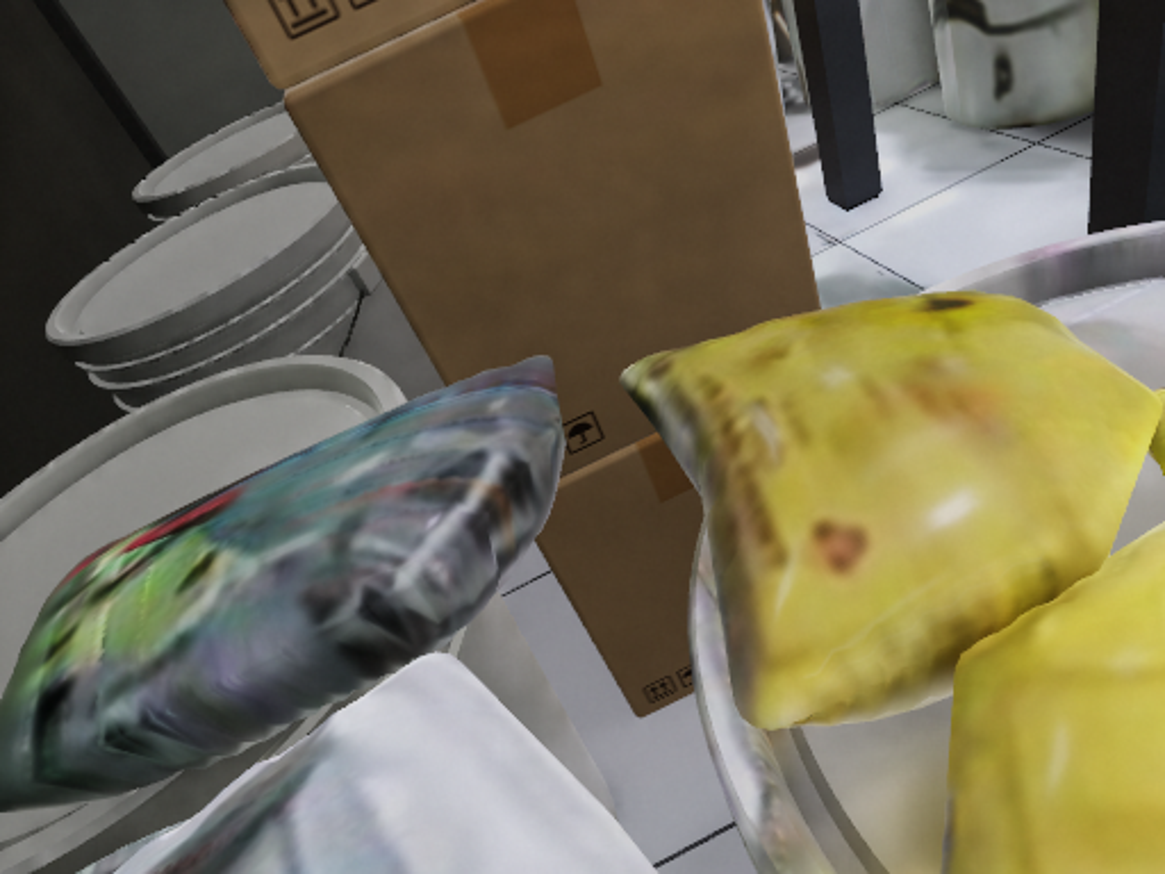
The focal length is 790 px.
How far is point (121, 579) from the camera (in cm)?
25.3
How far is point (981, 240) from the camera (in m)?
0.948
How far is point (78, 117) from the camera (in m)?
1.115
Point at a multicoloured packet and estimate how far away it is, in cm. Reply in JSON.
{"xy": [171, 595], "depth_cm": 24.0}
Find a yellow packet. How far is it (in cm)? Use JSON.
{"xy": [938, 526], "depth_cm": 16.4}
